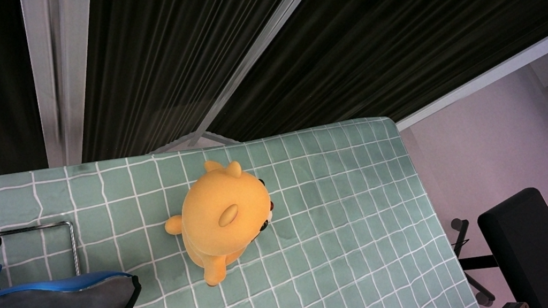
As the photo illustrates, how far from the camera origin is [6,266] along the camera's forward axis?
395 mm

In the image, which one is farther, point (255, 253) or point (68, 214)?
point (255, 253)

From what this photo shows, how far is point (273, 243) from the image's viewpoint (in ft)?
1.826

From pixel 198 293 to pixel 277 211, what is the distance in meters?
0.176

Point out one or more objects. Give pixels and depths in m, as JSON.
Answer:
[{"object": "stand", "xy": [77, 270], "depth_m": 0.418}]

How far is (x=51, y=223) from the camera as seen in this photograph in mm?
425

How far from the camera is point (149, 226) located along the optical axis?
1.574 feet

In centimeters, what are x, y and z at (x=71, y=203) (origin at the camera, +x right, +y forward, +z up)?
(-25.5, 44.7, -6.3)

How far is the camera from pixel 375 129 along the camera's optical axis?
0.758 m

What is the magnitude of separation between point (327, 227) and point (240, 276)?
18.1 centimetres

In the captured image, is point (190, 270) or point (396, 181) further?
point (396, 181)

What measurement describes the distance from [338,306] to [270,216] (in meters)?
0.275

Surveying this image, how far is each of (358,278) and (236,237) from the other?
34.0 centimetres

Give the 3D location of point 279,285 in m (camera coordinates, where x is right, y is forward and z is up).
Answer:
(0.008, 0.535, -0.199)

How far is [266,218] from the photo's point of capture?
363 mm

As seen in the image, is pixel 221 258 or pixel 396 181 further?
pixel 396 181

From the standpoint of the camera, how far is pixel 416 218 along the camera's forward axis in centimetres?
72.3

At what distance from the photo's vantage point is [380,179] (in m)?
0.714
